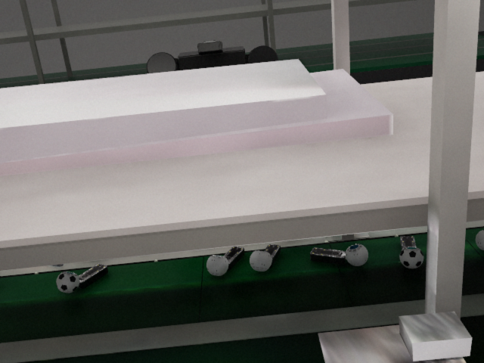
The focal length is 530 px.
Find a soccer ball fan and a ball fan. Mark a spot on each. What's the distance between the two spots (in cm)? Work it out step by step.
Soccer ball fan: pixel (89, 277), depth ~ 161.5 cm
Ball fan: pixel (268, 258), depth ~ 154.6 cm
Gap in the image plane ~ 54.4 cm
Depth gap = 161.5 - 154.6 = 6.9 cm
Distance = sqrt(gap in the image plane**2 + depth gap**2) = sqrt(54.4**2 + 6.9**2) = 54.8 cm
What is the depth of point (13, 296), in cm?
160.8
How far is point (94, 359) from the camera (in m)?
1.300
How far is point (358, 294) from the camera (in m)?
1.441
